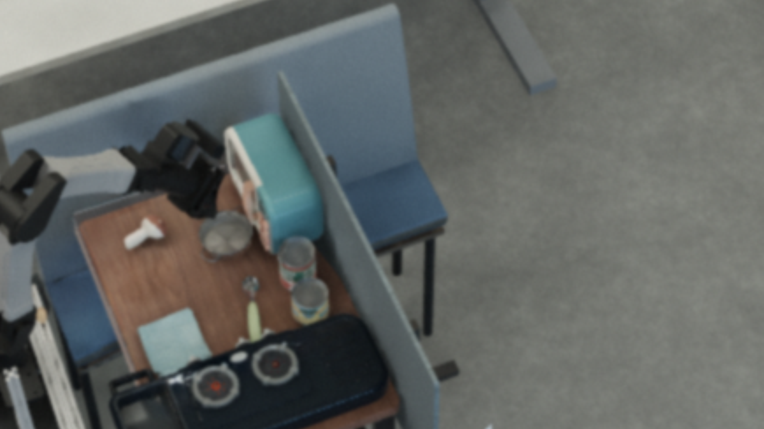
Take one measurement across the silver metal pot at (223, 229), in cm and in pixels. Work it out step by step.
Actual size ≈ 10.1 cm
Edge pixels: (201, 242), (252, 228)
Apparent size = √((252 − 201)² + (242 − 228)²) = 53 px
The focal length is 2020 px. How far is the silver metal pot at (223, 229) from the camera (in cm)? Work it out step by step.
Depth = focal length × actual size / apparent size = 2020 × 10.1 / 53 = 384.9 cm
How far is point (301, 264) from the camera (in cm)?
358.7
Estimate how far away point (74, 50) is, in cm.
395.4
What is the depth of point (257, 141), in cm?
365.1
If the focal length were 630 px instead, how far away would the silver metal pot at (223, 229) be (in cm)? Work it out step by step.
Depth = focal length × actual size / apparent size = 630 × 10.1 / 53 = 120.1 cm
